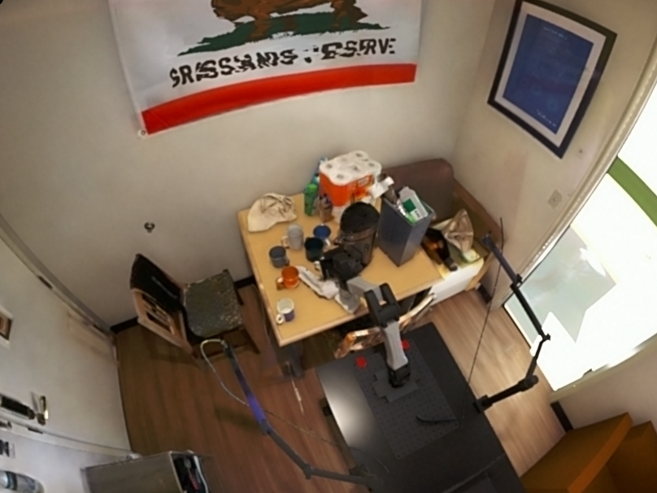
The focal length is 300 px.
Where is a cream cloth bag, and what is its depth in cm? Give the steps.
Pixel: (258, 220)
Edge pixels: (248, 214), (295, 207)
Size in pixels = √((295 − 248)² + (214 − 207)²) = 48 px
True size ≈ 27.9 cm
Depth = focal length × true size / size in pixels = 300 × 27.9 / 48 = 174.4 cm
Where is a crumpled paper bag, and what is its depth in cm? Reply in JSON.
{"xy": [463, 241], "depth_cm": 197.5}
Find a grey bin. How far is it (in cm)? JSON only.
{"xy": [395, 225], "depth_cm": 139.5}
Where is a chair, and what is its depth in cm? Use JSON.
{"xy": [206, 311], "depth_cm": 167.4}
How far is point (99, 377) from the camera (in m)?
1.490
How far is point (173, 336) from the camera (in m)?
1.423
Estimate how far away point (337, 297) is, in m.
1.412
